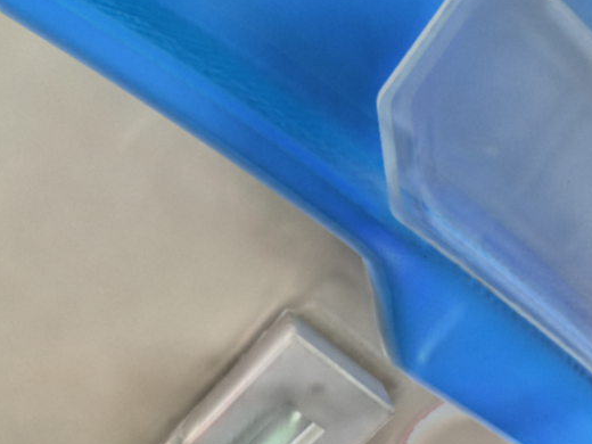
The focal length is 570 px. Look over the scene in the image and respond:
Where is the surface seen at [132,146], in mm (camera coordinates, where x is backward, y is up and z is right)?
(-115, 16, -34)

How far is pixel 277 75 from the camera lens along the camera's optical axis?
111 mm

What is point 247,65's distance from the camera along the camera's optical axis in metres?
0.108

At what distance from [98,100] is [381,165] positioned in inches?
2.38

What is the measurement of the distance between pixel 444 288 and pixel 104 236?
0.072 metres

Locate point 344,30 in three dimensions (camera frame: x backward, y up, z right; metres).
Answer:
(-0.111, 0.039, 0.010)

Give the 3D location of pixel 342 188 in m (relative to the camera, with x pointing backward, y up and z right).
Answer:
(-0.098, 0.006, 0.008)

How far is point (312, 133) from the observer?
10.3 centimetres

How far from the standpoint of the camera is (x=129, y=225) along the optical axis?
11.9 cm

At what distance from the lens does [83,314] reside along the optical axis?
0.403ft

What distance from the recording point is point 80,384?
0.127 m

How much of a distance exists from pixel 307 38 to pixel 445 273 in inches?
2.10

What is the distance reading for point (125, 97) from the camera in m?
0.112

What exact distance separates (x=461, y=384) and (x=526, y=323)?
0.71 inches

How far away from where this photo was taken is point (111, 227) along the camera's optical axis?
0.119 m

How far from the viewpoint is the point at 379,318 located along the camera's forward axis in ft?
0.355

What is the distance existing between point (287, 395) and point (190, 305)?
3.0 centimetres

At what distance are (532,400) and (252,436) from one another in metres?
0.062
